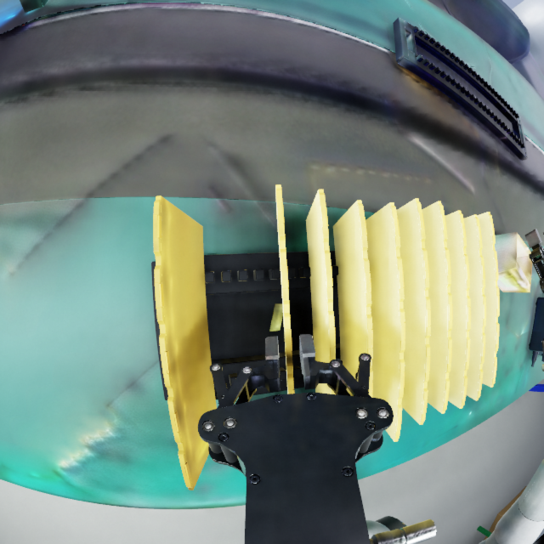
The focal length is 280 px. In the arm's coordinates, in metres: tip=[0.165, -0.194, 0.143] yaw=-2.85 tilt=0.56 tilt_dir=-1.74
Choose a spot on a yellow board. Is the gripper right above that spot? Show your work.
Yellow board: pixel (280, 225)
Going straight down, the gripper lands at: (251, 322)
Error right in the image ≈ 0.001 m
Error up in the image ≈ 0.080 m
Image right, in the arm's axes = (cos(yaw), sin(yaw)) = (cos(-2.85), sin(-2.85)) = (-0.958, -0.287)
Image up, in the arm's axes = (-sin(yaw), cos(yaw)) = (0.287, -0.958)
Move = error right · image right + error up · image up = 0.001 · (-0.958, -0.287) + 0.080 · (0.287, -0.958) = (0.022, -0.077) m
Goal = tip + move = (0.165, -0.194) + (0.022, -0.077) = (0.187, -0.271) m
Distance to move = √(0.022² + (-0.077)²) = 0.080 m
Lined up (within 0.02 m)? 0.080 ≥ 0.02, so no
